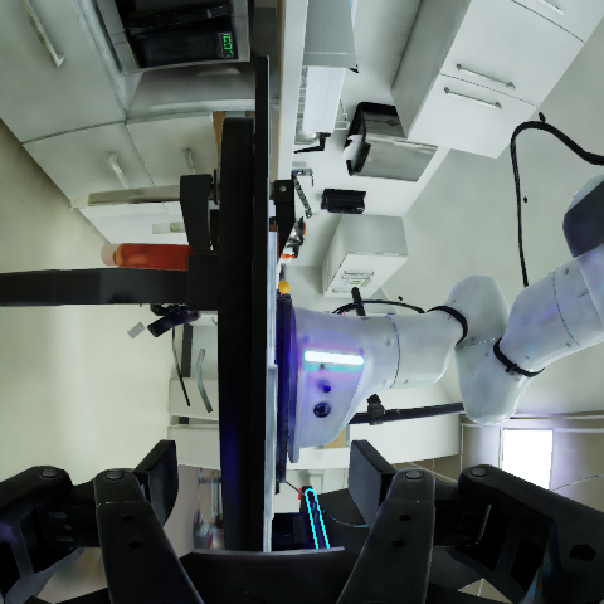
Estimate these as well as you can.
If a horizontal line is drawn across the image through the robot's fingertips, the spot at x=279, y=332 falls above it.
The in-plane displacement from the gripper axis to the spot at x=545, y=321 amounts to 340 mm right and 57 mm up.
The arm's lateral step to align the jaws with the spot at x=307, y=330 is 58 mm right.
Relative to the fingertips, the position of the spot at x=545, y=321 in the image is higher.
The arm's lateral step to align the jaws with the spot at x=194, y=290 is 52 mm left.
